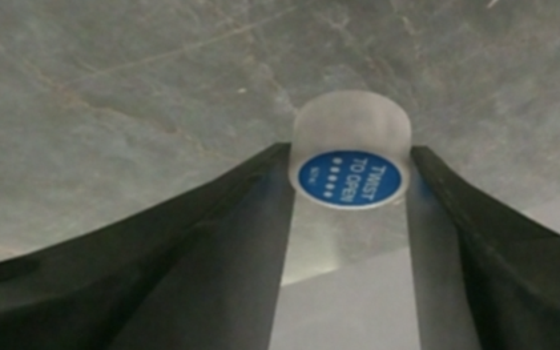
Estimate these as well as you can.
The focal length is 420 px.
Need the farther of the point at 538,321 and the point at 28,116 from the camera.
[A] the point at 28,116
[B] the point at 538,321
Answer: [A] the point at 28,116
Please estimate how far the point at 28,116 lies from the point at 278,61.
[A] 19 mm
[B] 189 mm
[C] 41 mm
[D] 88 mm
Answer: [D] 88 mm
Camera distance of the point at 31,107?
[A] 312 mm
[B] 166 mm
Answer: [B] 166 mm
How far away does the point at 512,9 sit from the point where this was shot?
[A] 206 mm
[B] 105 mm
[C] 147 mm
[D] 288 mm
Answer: [C] 147 mm
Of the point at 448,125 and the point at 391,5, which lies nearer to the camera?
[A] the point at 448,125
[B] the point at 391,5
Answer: [B] the point at 391,5
